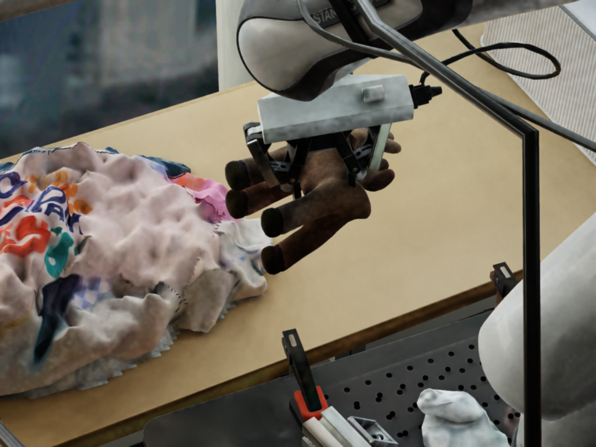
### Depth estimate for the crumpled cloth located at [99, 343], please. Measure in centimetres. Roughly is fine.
Approximately 168 cm.

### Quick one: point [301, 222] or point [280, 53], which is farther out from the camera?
I think point [301, 222].

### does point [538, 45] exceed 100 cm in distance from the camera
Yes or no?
yes

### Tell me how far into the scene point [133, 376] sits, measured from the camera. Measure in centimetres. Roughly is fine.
The depth is 174 cm.

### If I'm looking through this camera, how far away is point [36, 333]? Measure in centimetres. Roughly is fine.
Around 167 cm.

